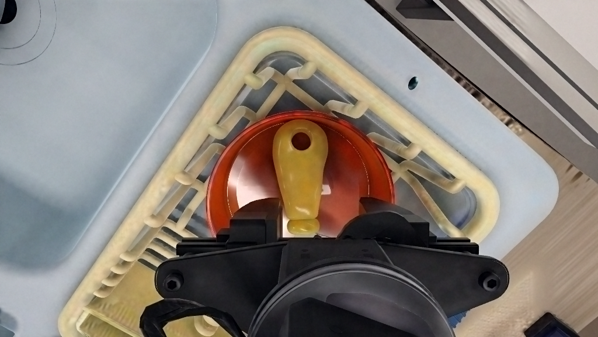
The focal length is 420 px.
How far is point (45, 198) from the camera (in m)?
0.243
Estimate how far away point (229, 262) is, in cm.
12.0
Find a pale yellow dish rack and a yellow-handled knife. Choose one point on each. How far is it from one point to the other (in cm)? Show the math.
Pale yellow dish rack: at (83, 318), depth ~ 19.7 cm
Yellow-handled knife: at (295, 187), depth ~ 20.0 cm
Gap in the image plane ~ 11.8 cm
Depth gap = 20.0 - 19.7 = 0.3 cm
Distance = sqrt(gap in the image plane**2 + depth gap**2) = sqrt(11.8**2 + 0.3**2) = 11.8 cm
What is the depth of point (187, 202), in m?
0.244
